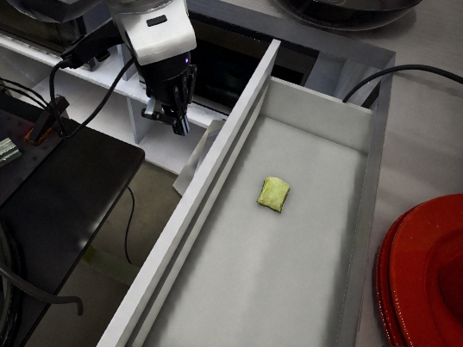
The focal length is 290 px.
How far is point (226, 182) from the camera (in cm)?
58.7
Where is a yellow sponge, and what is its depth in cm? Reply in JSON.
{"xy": [278, 187], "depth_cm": 56.7}
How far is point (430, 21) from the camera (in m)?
0.584
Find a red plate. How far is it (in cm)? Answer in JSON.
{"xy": [378, 293], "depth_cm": 26.5}
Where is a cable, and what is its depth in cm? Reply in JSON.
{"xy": [3, 322], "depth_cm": 33.6}
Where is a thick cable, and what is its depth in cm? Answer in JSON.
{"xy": [62, 300], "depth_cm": 36.5}
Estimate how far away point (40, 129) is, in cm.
51.0
